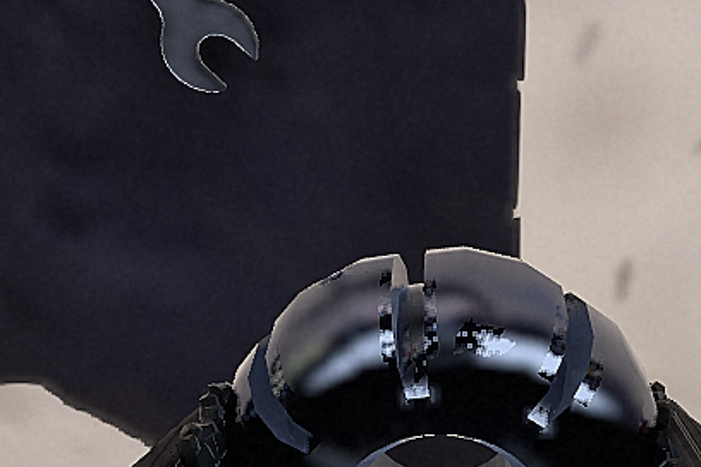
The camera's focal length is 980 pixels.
Getting the TCP in line with the open-ended spanner @ (191, 7) takes 43 millimeters left and 17 millimeters up.
Projected onto the approach axis, the distance from the fingertips to the open-ended spanner @ (191, 7) comes to 76 millimeters.
